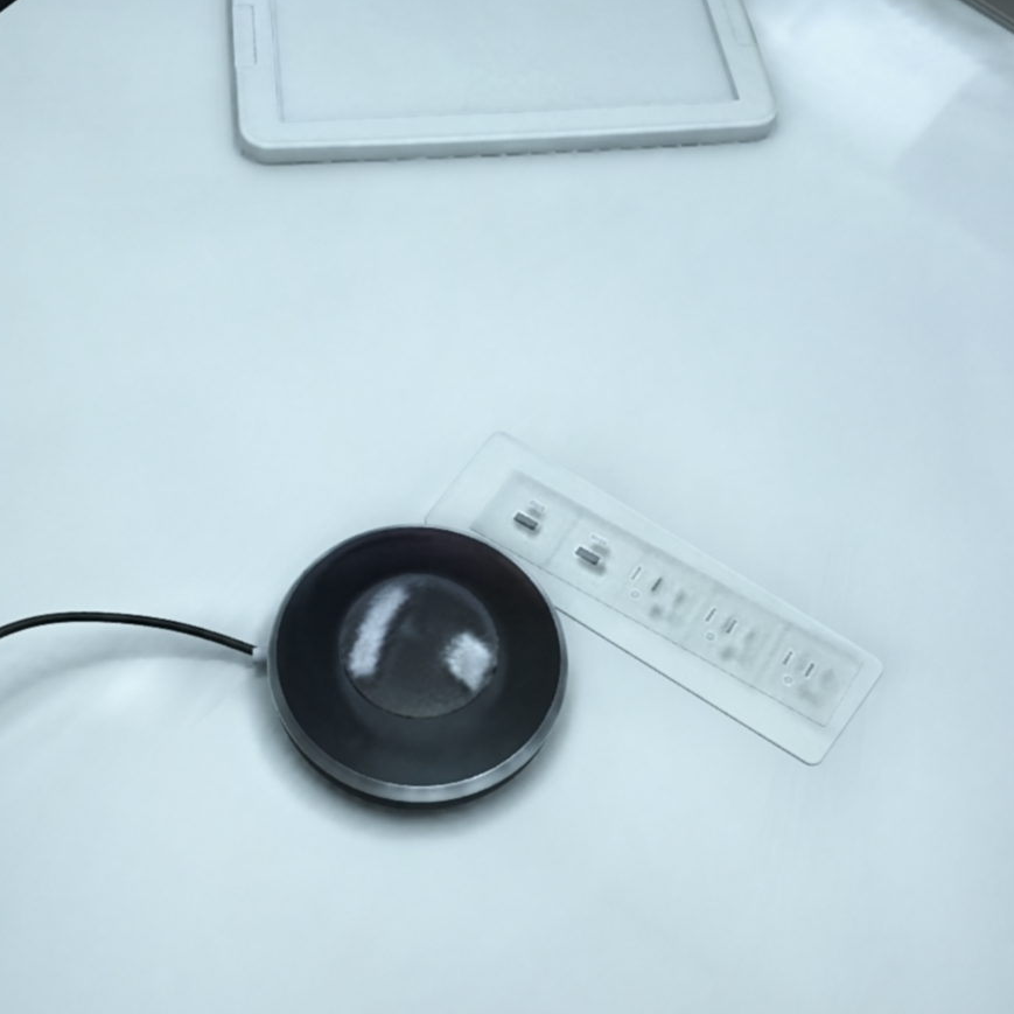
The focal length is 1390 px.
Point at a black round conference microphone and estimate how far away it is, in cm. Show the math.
Location: (368, 641)
Edge pixels: (267, 666), (568, 666)
Span in pixels = 568 - 267 = 301 px
Actual span ~ 13.6 cm
Depth = focal length * actual span / span in pixels = 1390 * 13.6 / 301 = 62.8 cm
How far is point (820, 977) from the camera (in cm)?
58.6
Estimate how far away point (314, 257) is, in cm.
80.0
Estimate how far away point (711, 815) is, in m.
0.62
